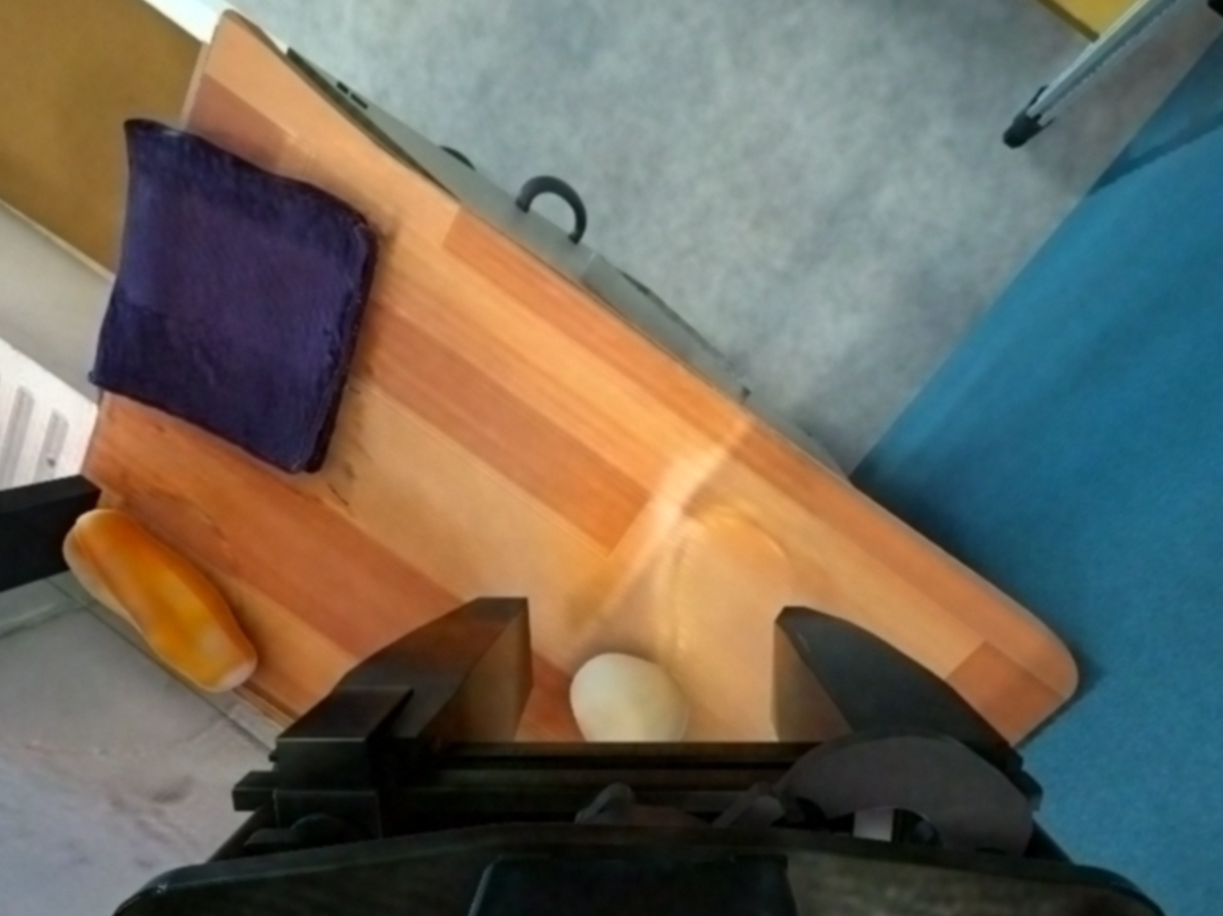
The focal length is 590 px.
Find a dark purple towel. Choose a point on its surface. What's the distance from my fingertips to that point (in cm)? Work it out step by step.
Where the fingertips would meet: at (646, 667), depth ≈ 12.2 cm
Dark purple towel: at (215, 265), depth ≈ 22.8 cm
Forward = object depth − fingertip depth = 22.8 − 12.2 = 10.6 cm
Right of the fingertips ≈ -16.7 cm
Down from the fingertips ≈ -13.0 cm
Distance = √(forward² + right² + down²) = √(10.6² + (-16.7)² + (-13.0)²) = 23.7 cm
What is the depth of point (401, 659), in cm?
9.1
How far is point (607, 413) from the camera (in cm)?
22.5
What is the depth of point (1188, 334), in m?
0.31
